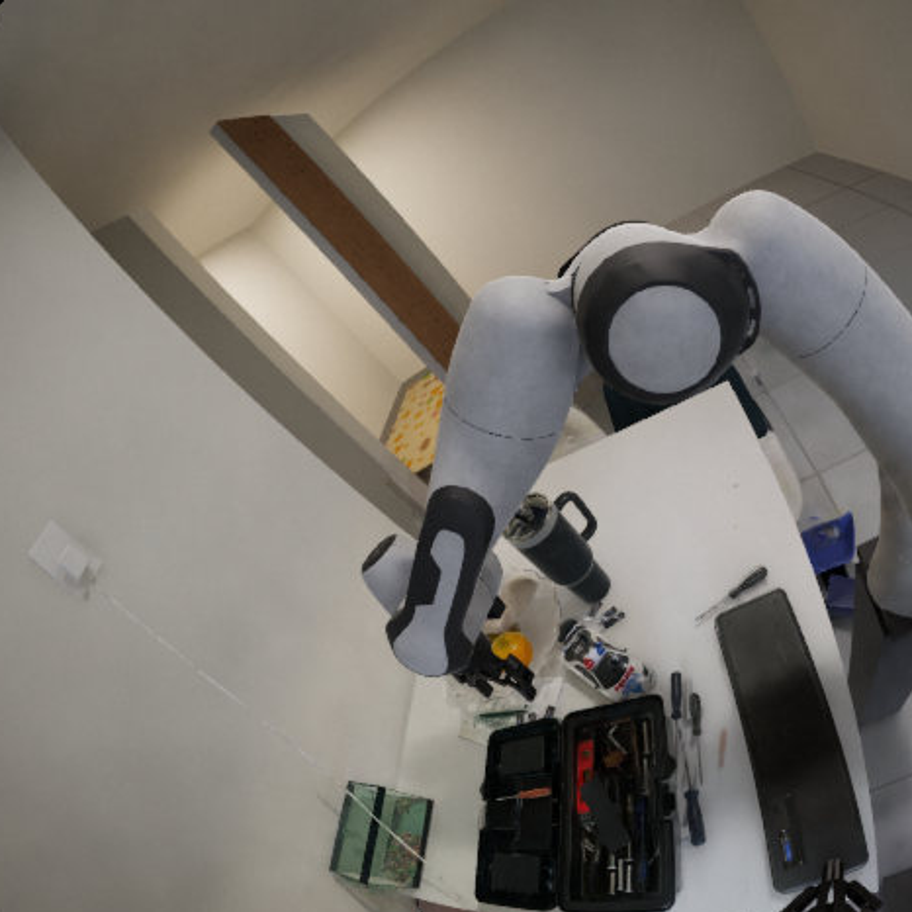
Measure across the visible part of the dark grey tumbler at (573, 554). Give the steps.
Real size ≈ 12.9 cm
Endpoints: (550, 581), (596, 529)
Size in the image = √((596 - 550)² + (581 - 529)²) = 69 px
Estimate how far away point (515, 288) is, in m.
0.322
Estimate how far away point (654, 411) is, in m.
1.361
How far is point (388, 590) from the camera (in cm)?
56.0
